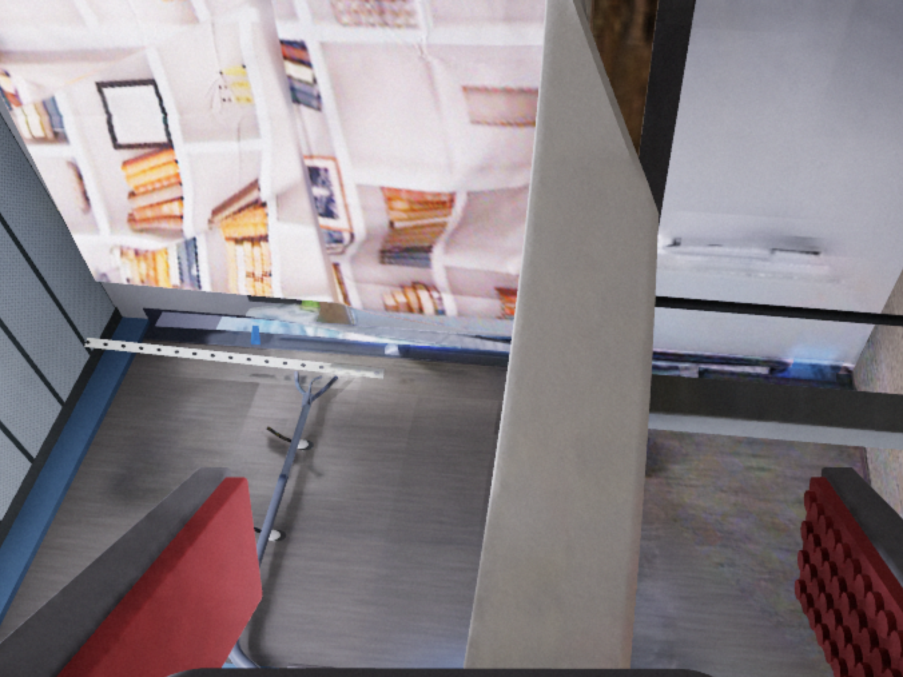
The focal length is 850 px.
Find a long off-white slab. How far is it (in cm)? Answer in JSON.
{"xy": [593, 303], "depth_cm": 12.7}
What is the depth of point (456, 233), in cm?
135.0
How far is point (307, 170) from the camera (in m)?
1.282
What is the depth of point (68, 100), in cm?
123.1
